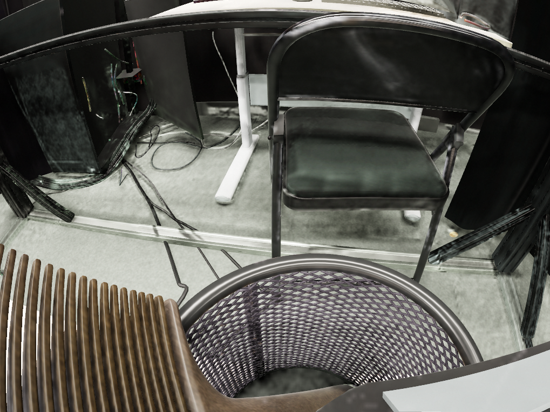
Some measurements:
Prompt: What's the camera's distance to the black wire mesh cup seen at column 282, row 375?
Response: 15 centimetres.

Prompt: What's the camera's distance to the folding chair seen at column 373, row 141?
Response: 75 centimetres.

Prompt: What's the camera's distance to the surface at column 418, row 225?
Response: 111 centimetres.

